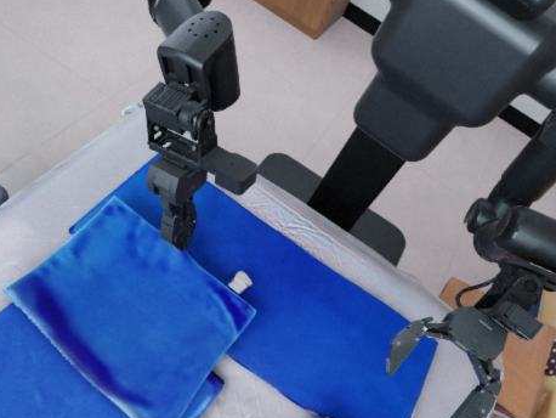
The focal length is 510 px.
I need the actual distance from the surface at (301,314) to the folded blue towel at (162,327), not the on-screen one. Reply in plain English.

The surface at (301,314) and the folded blue towel at (162,327) sit about 27.0 cm from each other.

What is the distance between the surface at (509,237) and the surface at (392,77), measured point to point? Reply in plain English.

As the crow flies, the surface at (509,237) to the surface at (392,77) is 34.8 cm.

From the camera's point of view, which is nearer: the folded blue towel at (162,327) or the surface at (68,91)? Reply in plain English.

The nearer to the camera, of the folded blue towel at (162,327) and the surface at (68,91), is the folded blue towel at (162,327).

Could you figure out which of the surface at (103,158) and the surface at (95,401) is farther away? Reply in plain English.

Of the two, the surface at (103,158) and the surface at (95,401), the farther is the surface at (103,158).

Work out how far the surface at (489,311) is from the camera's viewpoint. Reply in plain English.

The camera depth at the surface at (489,311) is 75.5 cm.

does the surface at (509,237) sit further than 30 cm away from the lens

yes

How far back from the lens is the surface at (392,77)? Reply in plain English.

In camera coordinates, the surface at (392,77) has a depth of 95.1 cm.

